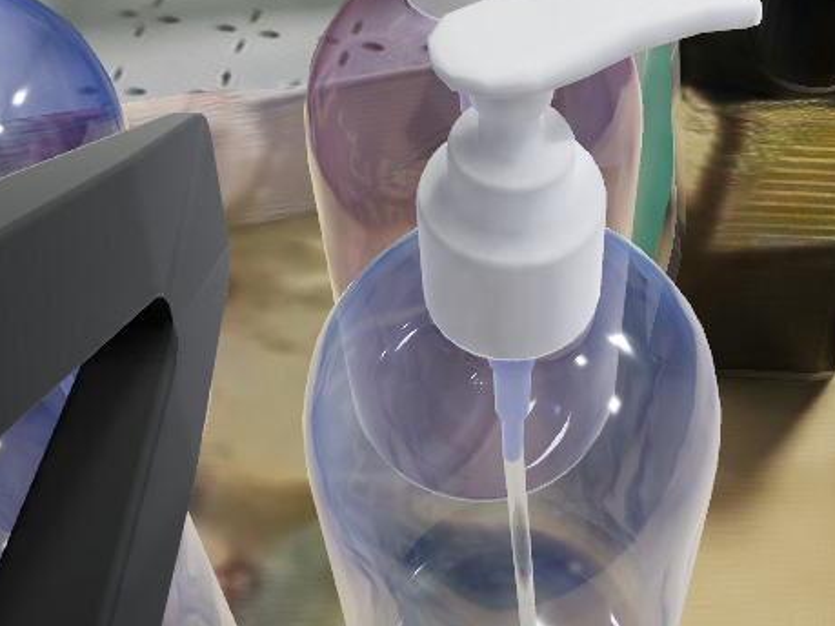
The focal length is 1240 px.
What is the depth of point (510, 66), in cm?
14.7
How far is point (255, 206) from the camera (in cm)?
38.4
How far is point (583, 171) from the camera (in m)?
0.17
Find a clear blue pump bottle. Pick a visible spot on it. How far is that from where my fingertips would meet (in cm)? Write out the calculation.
Where the fingertips would meet: at (549, 186), depth ≈ 9.4 cm
Clear blue pump bottle: at (557, 515), depth ≈ 18.2 cm
Ahead = object depth - fingertip depth = 18.2 - 9.4 = 8.8 cm
Right of the fingertips ≈ 0.2 cm
Down from the fingertips ≈ 5.2 cm
Total distance = sqrt(ahead^2 + right^2 + down^2) = sqrt(8.8^2 + 0.2^2 + 5.2^2) = 10.2 cm
